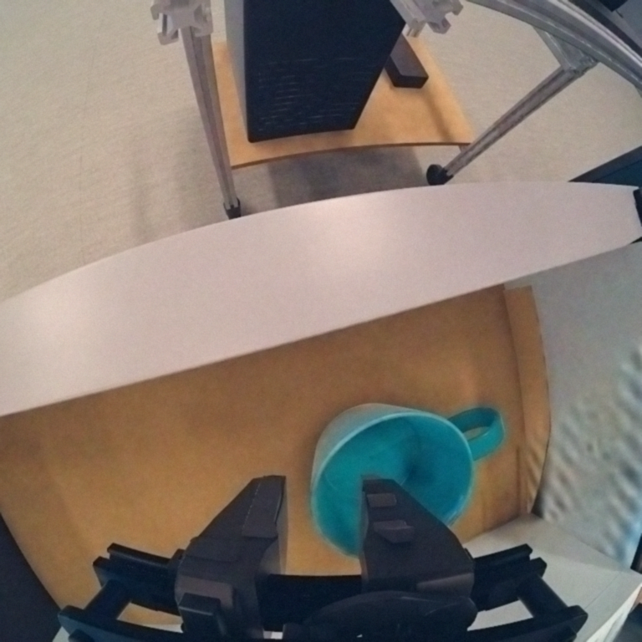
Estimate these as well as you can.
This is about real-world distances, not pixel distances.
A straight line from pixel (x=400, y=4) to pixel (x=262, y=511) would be 0.189 m long.
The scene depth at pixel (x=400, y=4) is 0.086 m.
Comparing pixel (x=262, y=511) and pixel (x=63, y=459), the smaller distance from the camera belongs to pixel (x=262, y=511).
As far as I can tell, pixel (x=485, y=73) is 0.690 m from the camera.
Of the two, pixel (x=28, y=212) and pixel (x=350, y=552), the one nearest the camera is pixel (x=350, y=552).
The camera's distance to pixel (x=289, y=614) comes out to 0.042 m.
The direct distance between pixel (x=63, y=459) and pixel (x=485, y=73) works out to 1.209 m.
